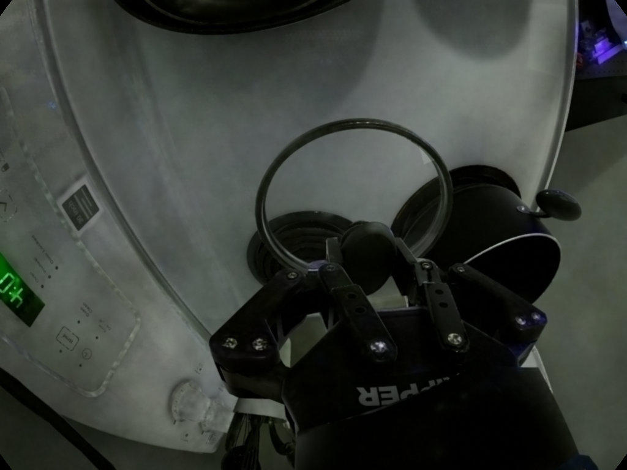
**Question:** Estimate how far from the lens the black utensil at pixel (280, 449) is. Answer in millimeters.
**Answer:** 400 millimeters.

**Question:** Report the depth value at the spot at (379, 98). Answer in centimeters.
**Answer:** Roughly 23.9 centimeters.

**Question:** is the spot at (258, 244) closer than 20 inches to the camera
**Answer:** Yes.

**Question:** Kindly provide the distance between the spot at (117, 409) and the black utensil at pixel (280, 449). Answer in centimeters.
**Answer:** roughly 38.0 centimeters

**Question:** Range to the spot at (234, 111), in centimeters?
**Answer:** Somewhere near 24.7 centimeters.

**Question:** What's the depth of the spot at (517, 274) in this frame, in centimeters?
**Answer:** I'd estimate 33.8 centimeters.

